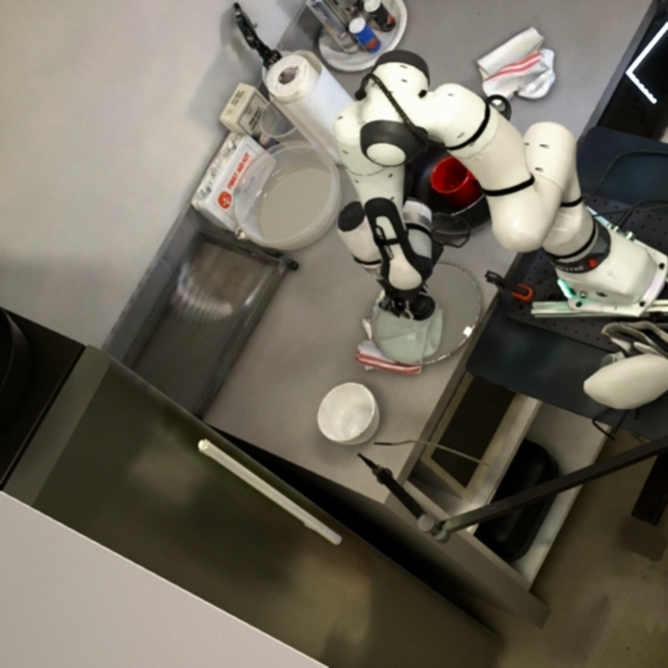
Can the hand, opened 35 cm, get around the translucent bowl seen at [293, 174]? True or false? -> true
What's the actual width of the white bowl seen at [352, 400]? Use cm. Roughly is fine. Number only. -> 13
